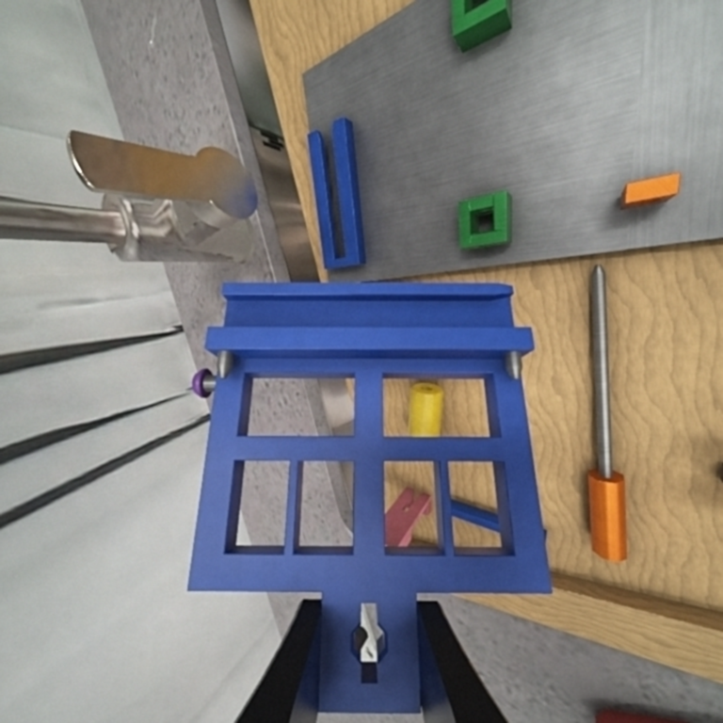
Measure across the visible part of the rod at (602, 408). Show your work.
Real span ≈ 16.2 cm
Edges: (596, 264), (610, 560)
Span in the image = sqrt((610 - 596)^2 + (560 - 264)^2) = 296 px
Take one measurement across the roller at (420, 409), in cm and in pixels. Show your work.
Real span ≈ 2.2 cm
Edges: (409, 409), (441, 411)
Span in the image = sqrt((441 - 409)^2 + (411 - 409)^2) = 32 px
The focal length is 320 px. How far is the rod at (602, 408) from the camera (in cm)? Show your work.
Depth = focal length * real span / span in the image = 320 * 16.2 / 296 = 17.5 cm
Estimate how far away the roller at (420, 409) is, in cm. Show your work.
Depth = focal length * real span / span in the image = 320 * 2.2 / 32 = 22.0 cm
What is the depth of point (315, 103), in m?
0.22
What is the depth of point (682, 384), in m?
0.16
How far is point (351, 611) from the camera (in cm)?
9.2
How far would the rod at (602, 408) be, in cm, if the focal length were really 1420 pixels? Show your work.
Depth = focal length * real span / span in the image = 1420 * 16.2 / 296 = 77.7 cm
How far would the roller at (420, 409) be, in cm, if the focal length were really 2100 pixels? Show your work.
Depth = focal length * real span / span in the image = 2100 * 2.2 / 32 = 144.4 cm
